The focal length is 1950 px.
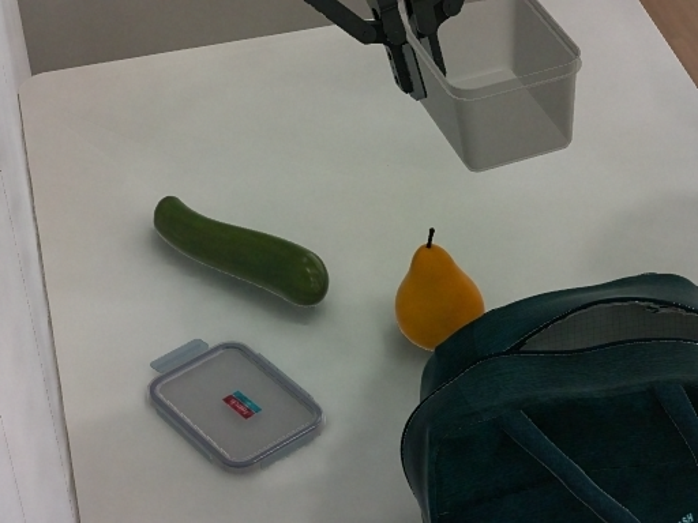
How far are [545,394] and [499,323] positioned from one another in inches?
2.95

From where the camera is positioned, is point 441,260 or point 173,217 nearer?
point 441,260

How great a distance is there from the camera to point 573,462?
114.8 centimetres

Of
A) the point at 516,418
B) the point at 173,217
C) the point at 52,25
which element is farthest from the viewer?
the point at 52,25

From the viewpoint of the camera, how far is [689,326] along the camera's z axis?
127.2 centimetres

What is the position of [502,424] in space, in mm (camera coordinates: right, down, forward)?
(91, 97, 1159)

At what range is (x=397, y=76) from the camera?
47.29 inches

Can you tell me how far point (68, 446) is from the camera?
142.1 centimetres

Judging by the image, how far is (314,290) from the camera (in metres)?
1.502

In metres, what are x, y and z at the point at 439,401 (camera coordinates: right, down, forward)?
(0.055, 0.085, 1.185)

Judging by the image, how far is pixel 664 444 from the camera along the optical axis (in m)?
1.185

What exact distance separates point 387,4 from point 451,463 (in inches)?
11.02

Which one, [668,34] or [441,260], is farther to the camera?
[668,34]

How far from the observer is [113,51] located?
9.894ft

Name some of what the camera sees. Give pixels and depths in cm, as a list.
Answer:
- lunch box lid (214,405): 143.7 cm
- orange yellow pear (420,297): 144.5 cm
- green cucumber (289,270): 150.7 cm

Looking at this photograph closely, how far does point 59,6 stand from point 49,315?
1.485 m

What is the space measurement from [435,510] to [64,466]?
28.7 centimetres

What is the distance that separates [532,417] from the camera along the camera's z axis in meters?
1.166
